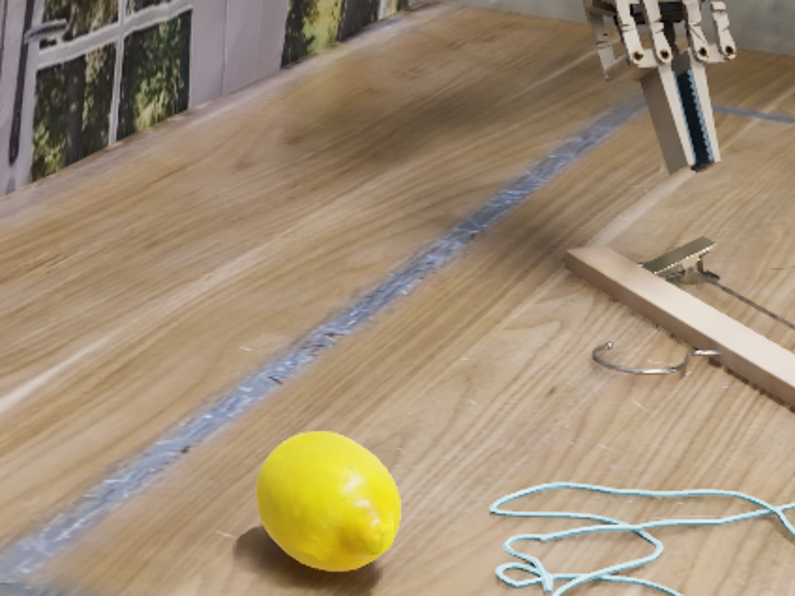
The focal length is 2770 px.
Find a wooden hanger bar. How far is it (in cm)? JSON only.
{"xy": [689, 315], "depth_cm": 155.9}
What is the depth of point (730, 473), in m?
1.369
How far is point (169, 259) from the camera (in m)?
1.613
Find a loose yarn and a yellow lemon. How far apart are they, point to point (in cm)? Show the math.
Loose yarn: pixel (580, 580), depth ≈ 121.2 cm
Yellow lemon: pixel (342, 506), depth ≈ 117.3 cm
Difference in the image plane ≈ 10.6 cm
Depth difference = 121.2 - 117.3 = 3.9 cm
Straight-line distance = √(difference in the image plane² + depth difference²) = √(10.6² + 3.9²) = 11.3 cm
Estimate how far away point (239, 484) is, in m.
1.295
